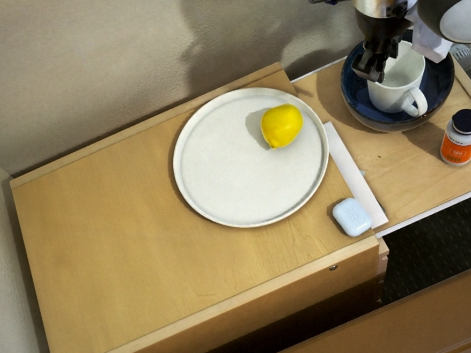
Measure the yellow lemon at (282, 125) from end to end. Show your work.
True span: about 7.0 cm
Edges: (262, 132), (303, 118)
Span in the image = sqrt((303 - 262)^2 + (132 - 118)^2) = 43 px
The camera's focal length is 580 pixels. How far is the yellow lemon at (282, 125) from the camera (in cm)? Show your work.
Distance from the camera = focal length * true span / span in the image = 580 * 7.0 / 43 = 94.4 cm
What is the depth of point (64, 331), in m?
0.935
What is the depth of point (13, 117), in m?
1.085
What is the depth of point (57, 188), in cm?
104.9
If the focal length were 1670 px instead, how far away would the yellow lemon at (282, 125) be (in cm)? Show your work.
Distance from the camera = focal length * true span / span in the image = 1670 * 7.0 / 43 = 271.9 cm
